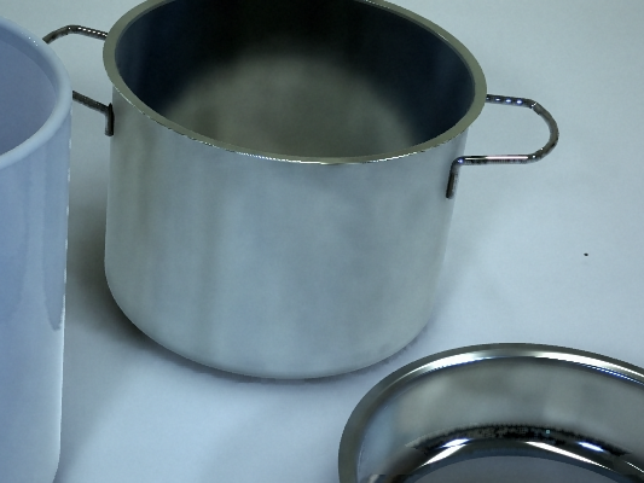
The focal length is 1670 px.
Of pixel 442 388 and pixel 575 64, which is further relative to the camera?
pixel 575 64

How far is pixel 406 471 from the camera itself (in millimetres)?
393

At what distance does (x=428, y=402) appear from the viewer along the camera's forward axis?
393mm

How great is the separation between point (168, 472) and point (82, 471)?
20 millimetres

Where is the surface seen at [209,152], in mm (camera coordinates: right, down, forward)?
(-26, -20, 383)

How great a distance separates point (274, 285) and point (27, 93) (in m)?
0.079

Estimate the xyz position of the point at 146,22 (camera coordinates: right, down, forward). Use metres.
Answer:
(-0.046, -0.057, 0.434)

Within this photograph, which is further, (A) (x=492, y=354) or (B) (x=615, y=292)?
(B) (x=615, y=292)

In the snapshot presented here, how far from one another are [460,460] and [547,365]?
31 millimetres

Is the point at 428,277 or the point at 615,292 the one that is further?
the point at 615,292

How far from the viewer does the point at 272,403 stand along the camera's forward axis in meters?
0.412

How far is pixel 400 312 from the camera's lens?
0.420m

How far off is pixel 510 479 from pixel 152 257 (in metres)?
0.102

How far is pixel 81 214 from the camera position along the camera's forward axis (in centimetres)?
47.2

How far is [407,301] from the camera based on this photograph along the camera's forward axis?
1.378 feet

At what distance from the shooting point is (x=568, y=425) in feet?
1.333

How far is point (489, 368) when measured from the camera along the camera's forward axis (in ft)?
1.300

